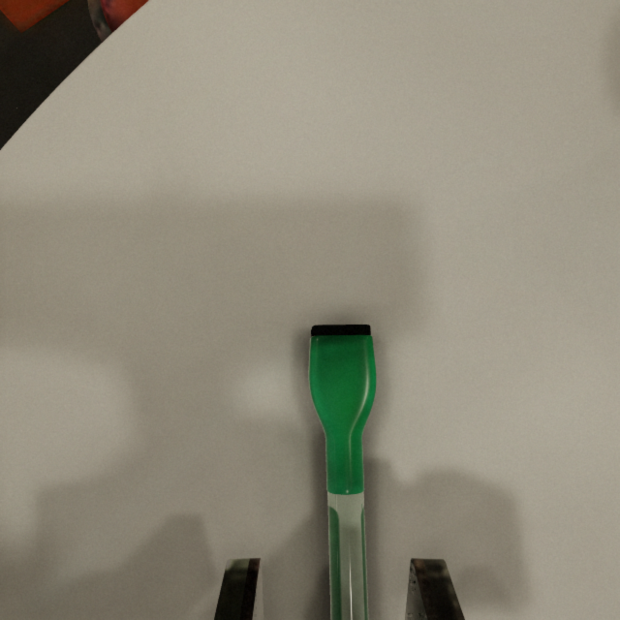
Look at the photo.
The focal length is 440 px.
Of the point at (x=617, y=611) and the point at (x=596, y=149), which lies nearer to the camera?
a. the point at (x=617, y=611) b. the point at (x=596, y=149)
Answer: a
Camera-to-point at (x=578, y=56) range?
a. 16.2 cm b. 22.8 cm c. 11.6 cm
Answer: a
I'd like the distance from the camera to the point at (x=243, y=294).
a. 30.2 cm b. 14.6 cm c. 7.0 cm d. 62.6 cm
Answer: b
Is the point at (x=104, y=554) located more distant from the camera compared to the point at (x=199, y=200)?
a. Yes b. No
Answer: b
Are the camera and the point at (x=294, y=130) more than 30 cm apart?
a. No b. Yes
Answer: a
